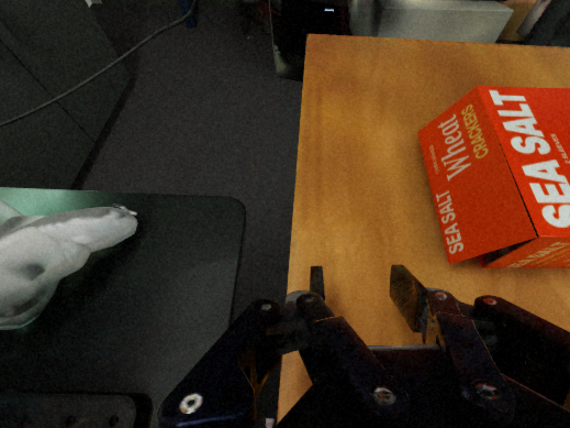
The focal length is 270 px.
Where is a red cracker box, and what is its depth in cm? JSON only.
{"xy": [516, 174], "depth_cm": 18.3}
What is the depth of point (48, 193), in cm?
23.8
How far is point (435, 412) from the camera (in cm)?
6.9
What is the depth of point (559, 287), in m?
0.209
